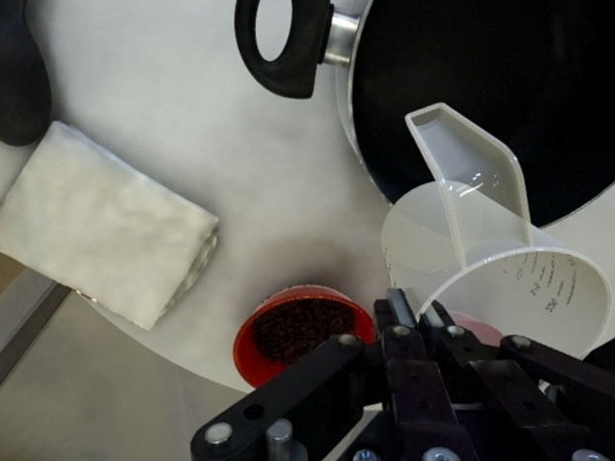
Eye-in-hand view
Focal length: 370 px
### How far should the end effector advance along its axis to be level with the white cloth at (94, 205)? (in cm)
17.3

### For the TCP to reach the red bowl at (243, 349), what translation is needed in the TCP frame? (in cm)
left 13.0, down 16.0, forward 22.1

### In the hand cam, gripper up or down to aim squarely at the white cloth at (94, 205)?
up

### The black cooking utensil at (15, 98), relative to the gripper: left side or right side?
left

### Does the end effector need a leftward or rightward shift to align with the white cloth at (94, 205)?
left

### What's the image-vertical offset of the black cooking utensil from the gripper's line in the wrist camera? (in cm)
up 10.3

